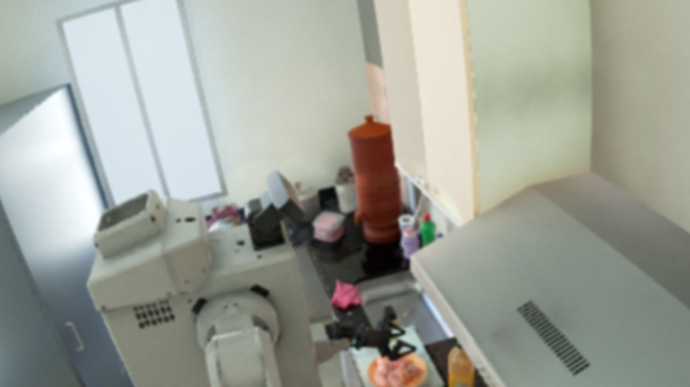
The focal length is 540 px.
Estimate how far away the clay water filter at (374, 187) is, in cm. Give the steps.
Real span ≈ 21.3 cm
Edges: (354, 189), (400, 185)
Apparent span = √((400 - 354)² + (189 - 185)²) = 46 px
Distance = focal length × real span / apparent span = 540 × 21.3 / 46 = 250.0 cm
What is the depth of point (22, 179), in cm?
175.8
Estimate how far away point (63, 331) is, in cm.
185.0
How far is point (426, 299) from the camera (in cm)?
227.6
